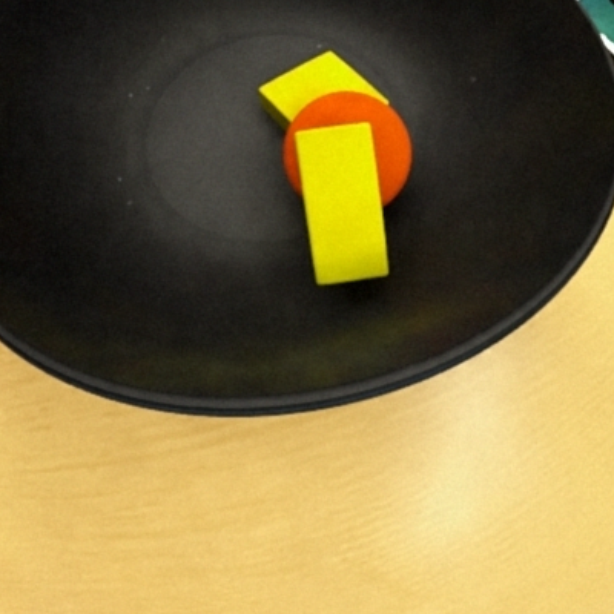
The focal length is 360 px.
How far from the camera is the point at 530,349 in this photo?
10.5 cm

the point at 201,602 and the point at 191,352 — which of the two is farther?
the point at 201,602

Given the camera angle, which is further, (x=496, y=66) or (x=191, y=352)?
(x=496, y=66)

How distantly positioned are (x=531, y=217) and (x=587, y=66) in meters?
0.04

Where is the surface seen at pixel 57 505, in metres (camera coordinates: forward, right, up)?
(0.096, -0.088, -0.074)

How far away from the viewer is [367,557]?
0.315ft

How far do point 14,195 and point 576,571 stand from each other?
231 mm

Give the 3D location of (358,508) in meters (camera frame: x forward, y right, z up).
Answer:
(0.098, 0.015, -0.062)

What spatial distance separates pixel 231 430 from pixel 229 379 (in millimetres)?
62

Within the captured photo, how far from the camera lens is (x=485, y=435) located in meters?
0.10

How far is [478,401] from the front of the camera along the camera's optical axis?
103mm

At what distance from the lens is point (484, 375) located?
0.10 metres

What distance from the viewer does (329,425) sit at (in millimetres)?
102

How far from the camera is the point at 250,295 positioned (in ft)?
0.32

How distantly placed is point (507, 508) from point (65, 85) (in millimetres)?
209

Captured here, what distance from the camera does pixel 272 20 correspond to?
0.12 meters

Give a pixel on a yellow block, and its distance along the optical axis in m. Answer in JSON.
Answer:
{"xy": [333, 211], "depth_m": 0.070}
